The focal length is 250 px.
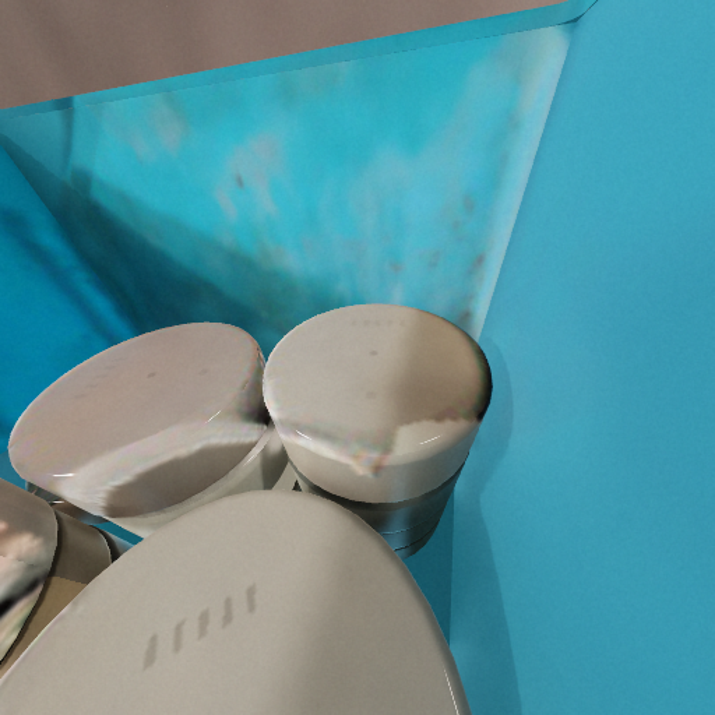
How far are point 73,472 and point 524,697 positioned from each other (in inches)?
5.45

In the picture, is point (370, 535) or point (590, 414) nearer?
point (590, 414)

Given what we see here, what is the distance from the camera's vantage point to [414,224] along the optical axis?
0.496 ft

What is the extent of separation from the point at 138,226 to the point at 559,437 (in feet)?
1.022

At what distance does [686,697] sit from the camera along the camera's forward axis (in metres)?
0.029

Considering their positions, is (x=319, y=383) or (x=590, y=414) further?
(x=319, y=383)

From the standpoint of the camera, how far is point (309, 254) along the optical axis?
185 millimetres

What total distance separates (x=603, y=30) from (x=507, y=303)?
8.5cm

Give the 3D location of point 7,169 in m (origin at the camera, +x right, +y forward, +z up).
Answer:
(-0.293, 0.212, 0.157)

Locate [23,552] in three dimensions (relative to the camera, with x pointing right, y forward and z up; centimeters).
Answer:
(-10.6, 8.0, -6.2)

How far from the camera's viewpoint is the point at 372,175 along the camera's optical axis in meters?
0.142

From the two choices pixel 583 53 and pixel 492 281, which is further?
pixel 492 281

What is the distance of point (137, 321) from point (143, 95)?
0.240m

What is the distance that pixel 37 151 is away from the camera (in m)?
0.201

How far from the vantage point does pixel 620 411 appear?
4.5cm

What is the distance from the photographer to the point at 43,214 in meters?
0.235

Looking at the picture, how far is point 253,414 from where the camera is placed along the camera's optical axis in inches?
4.46
